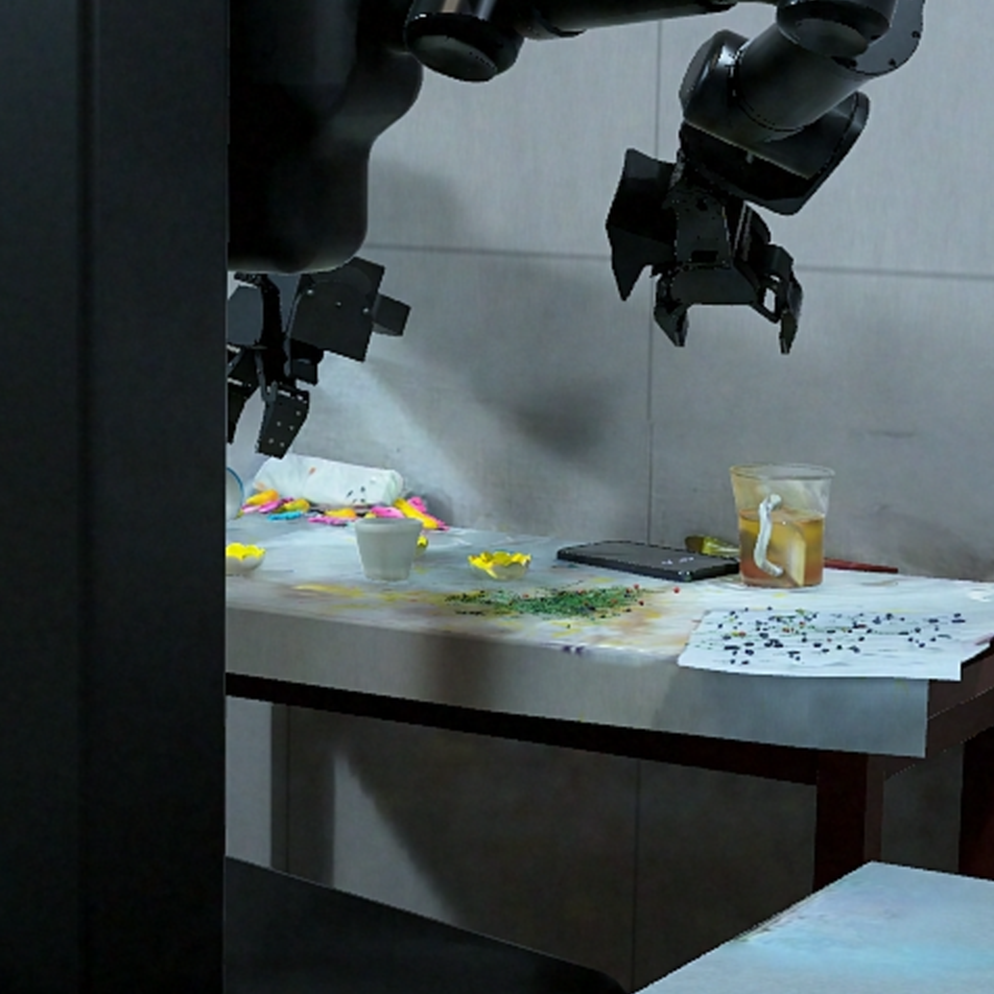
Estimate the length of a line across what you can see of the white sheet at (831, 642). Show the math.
Actual span ≈ 20.5 cm
Edges: (689, 637), (960, 648)
Apparent span = √((960 − 689)² + (648 − 637)²) = 271 px
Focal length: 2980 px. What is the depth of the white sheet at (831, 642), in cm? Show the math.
Depth = focal length × actual span / apparent span = 2980 × 20.5 / 271 = 225.4 cm
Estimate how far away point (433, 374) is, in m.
2.888
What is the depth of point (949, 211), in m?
2.577
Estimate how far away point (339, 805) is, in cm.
301.8
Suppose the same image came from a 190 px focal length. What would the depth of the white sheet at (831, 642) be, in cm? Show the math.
Depth = focal length × actual span / apparent span = 190 × 20.5 / 271 = 14.4 cm
